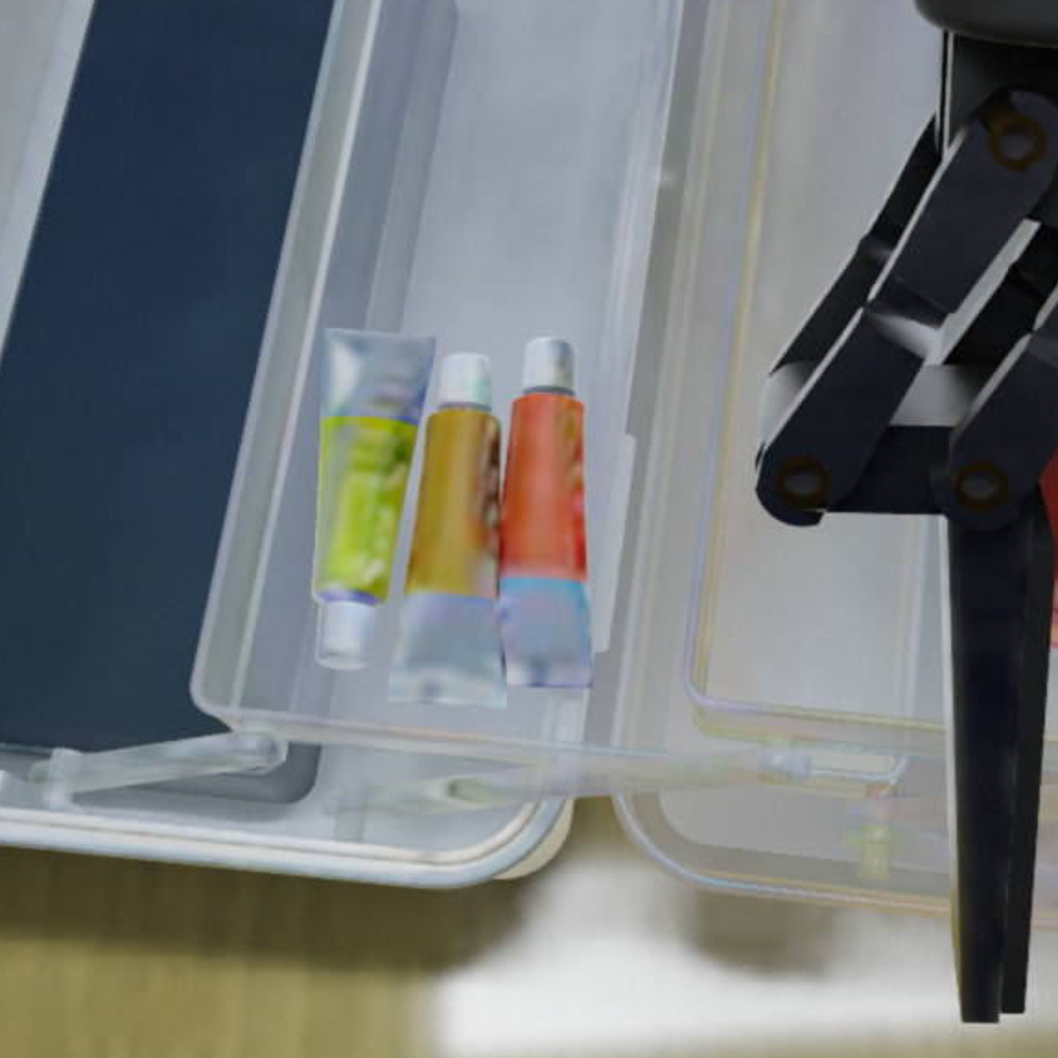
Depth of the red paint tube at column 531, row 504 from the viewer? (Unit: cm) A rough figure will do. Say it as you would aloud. Thirty-seven centimetres.
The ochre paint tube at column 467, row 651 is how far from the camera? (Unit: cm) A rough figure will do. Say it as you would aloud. Thirty-six centimetres.
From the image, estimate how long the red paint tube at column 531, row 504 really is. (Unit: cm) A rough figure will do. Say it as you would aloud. Five centimetres.
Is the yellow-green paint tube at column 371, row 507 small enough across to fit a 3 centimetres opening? Yes.
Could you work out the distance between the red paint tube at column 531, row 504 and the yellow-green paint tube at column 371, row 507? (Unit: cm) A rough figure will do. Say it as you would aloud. Three centimetres.
